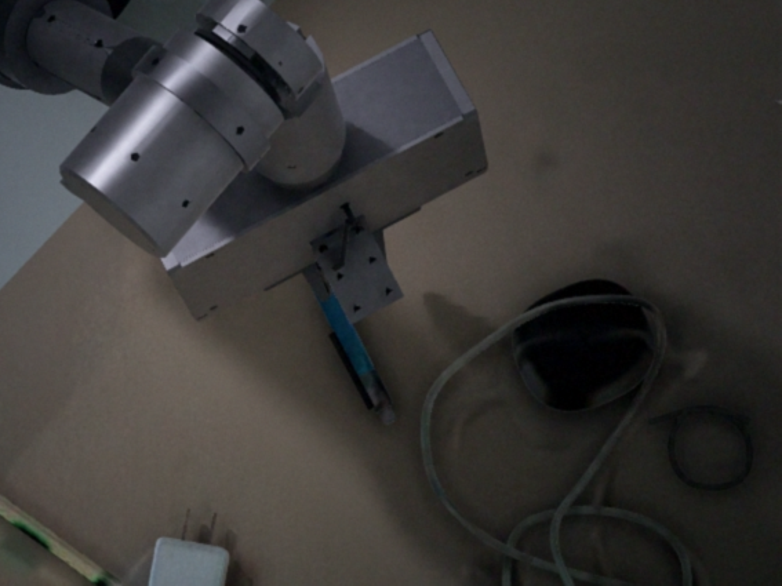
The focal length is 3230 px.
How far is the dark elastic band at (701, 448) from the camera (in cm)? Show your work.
Actual size ≈ 4.1 cm
Edges: (667, 448), (753, 448)
Apparent size = 753 - 667 = 86 px
Distance = focal length * actual size / apparent size = 3230 * 4.1 / 86 = 154.0 cm
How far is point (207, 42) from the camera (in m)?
1.241
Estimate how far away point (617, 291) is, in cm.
156.1
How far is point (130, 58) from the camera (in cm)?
126.0
